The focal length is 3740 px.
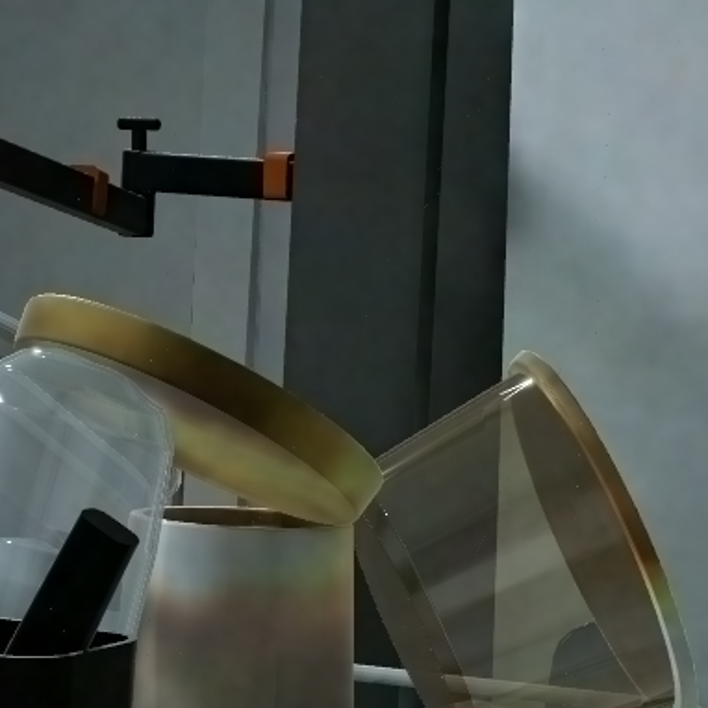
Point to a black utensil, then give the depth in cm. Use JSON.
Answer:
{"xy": [102, 569], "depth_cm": 84.0}

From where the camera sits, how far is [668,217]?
6.369ft

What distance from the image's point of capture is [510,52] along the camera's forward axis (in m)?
2.045

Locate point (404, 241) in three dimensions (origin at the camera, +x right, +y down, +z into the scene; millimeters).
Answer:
(28, -62, 2081)

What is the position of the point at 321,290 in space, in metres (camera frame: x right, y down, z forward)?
(-0.018, -0.036, 2.108)

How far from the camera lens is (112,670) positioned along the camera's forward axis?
0.859m

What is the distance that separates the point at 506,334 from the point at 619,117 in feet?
0.431

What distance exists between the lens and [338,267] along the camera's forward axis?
2103 millimetres

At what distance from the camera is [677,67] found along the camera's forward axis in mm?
1934

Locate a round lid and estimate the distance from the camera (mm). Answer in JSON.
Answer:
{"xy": [223, 451], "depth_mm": 984}

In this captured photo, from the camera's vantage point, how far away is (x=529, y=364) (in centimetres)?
107.2

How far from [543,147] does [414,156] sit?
0.416 ft

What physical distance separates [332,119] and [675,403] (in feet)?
0.937

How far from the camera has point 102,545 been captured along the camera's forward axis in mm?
839

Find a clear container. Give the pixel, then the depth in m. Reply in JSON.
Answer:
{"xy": [516, 612], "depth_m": 1.035}

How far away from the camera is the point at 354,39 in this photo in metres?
2.094

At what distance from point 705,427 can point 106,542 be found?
1.125 m
